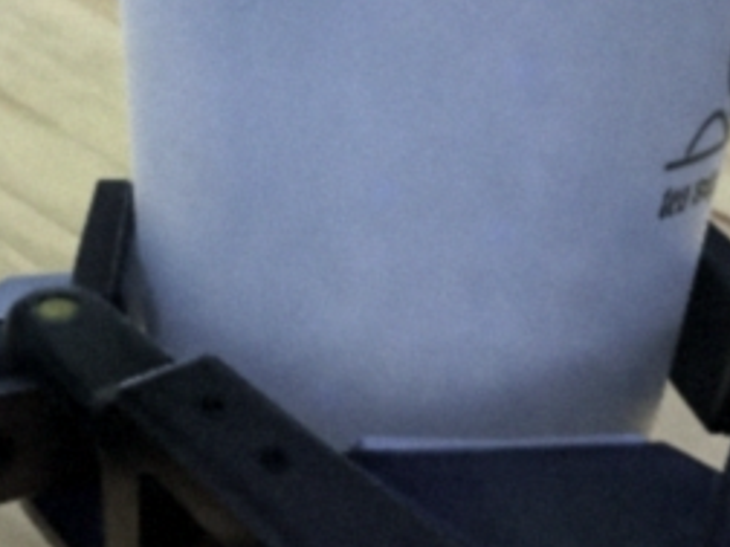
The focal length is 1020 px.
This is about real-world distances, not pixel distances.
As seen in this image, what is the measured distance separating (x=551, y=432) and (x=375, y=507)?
0.044 meters

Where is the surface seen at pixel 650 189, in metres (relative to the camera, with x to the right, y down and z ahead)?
(0.030, -0.009, 0.112)

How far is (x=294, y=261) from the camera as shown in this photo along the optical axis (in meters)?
0.110

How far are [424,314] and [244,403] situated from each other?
0.084ft

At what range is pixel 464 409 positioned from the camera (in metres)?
0.116

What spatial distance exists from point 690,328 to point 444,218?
5.8 centimetres

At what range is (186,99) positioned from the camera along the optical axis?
0.110 metres

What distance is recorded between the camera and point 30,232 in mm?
239

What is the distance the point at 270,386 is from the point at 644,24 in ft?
0.186

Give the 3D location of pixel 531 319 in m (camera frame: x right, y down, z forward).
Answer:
(0.018, 0.005, 0.112)

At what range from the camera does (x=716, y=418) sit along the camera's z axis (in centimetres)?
14.3

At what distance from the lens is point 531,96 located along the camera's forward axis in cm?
10.0

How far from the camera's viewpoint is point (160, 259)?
125mm

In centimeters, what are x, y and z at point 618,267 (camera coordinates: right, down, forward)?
(2.7, -0.1, 11.4)

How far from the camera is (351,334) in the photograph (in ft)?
0.368

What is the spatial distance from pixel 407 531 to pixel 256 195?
0.139 feet

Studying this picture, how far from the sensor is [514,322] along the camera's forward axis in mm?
112
